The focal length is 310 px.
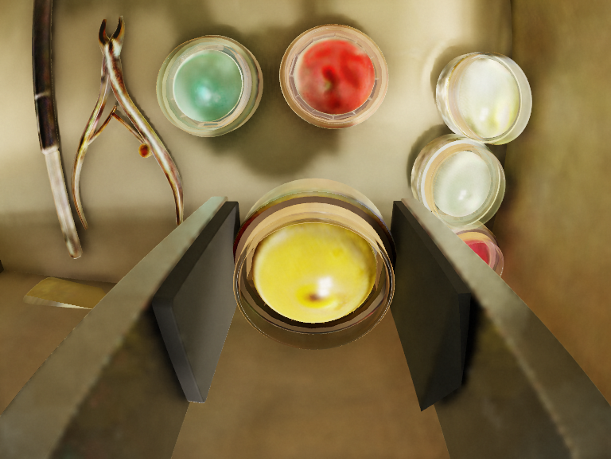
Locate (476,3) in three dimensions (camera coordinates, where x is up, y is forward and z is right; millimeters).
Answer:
(95, 92, 72)

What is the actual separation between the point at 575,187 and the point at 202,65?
5.28 inches

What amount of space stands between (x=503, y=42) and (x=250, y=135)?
0.389ft

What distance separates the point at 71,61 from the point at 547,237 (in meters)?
0.219

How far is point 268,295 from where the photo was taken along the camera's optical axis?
0.068m

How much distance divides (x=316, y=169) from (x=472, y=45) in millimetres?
87

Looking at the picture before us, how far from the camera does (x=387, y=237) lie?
0.066 m

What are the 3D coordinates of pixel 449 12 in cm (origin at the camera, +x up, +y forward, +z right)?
(8.8, 9.6, 5.9)

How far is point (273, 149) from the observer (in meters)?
0.122

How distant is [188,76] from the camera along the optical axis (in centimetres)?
9.5

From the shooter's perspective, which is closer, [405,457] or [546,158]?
[405,457]

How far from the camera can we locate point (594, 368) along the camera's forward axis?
0.191 ft

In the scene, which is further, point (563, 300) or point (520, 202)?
point (520, 202)

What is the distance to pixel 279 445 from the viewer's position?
2.99 inches

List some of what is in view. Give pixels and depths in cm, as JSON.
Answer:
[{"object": "metal cuticle nippers", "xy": [113, 62], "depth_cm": 10.1}, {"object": "red pot", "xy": [345, 87], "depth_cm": 9.6}, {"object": "mint green pot", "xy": [215, 77], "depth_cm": 9.5}, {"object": "pale yellow pot", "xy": [480, 112], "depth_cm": 9.7}, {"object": "pale green pot", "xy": [459, 178], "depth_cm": 10.7}]

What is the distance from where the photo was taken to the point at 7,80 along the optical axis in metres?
0.103

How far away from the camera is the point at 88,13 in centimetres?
9.5

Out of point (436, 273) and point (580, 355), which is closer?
point (436, 273)
